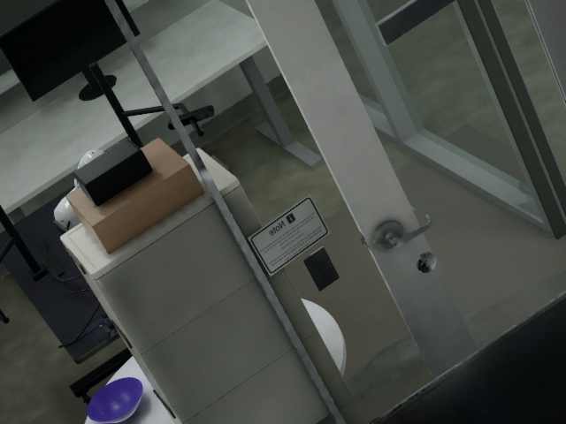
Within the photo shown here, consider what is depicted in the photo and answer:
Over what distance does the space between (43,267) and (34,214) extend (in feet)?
1.66

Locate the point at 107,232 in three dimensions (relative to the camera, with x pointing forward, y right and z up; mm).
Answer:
(3938, -462, -55)

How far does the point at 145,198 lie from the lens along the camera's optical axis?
155.51 inches

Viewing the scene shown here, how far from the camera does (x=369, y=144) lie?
4393 mm

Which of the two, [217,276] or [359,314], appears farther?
[359,314]

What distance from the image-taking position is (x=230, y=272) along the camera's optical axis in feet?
13.39

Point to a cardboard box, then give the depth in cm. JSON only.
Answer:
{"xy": [177, 185], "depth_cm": 397.6}

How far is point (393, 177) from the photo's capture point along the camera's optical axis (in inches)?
175.71

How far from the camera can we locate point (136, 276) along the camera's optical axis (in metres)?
3.97

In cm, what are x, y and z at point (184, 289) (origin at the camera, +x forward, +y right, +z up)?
(404.0, -26.6, -20.9)

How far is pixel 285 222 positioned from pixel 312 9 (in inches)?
23.71

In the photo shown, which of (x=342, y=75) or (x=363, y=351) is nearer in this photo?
(x=342, y=75)

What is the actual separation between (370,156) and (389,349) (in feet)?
5.00

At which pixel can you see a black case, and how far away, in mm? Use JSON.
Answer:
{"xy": [121, 171], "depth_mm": 3977}

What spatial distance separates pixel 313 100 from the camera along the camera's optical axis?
427.8 cm

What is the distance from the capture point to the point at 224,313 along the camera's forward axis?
4.12 meters

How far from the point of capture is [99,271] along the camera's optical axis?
3.92 meters

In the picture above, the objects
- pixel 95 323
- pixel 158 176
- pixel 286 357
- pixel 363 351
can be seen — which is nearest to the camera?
pixel 158 176

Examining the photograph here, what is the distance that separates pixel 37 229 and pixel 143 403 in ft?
4.45

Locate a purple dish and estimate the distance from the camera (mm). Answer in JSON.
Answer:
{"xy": [117, 397], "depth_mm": 4890}
